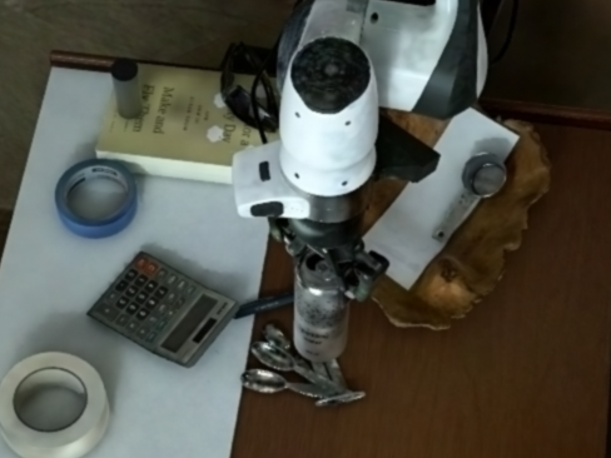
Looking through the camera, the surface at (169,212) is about 2.18 m away.
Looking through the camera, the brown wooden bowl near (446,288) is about 2.08 m away.
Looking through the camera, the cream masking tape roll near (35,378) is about 2.03 m away.
